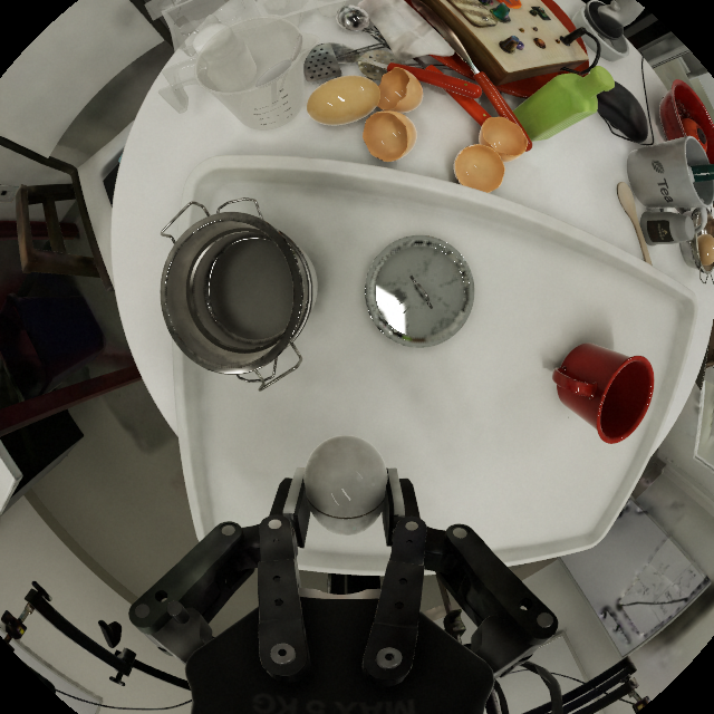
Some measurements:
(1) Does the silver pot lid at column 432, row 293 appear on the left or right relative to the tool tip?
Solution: Right.
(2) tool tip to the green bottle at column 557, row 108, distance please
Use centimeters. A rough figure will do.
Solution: Around 32 cm.
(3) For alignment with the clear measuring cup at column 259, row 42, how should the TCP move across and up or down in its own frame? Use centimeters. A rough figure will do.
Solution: 7 cm to the left, then 31 cm up.
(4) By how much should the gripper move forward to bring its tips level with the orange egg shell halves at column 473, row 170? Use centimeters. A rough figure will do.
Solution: Around 15 cm.
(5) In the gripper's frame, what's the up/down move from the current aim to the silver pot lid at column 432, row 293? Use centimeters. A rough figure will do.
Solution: 8 cm up.
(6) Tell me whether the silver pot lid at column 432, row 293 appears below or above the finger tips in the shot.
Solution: Above.
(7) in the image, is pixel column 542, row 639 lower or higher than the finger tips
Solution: Lower.
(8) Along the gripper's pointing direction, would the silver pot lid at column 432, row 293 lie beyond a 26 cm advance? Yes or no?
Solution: No.
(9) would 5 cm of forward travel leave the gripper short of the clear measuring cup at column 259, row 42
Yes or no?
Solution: Yes.
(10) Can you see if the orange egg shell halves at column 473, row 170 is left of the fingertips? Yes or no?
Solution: No.
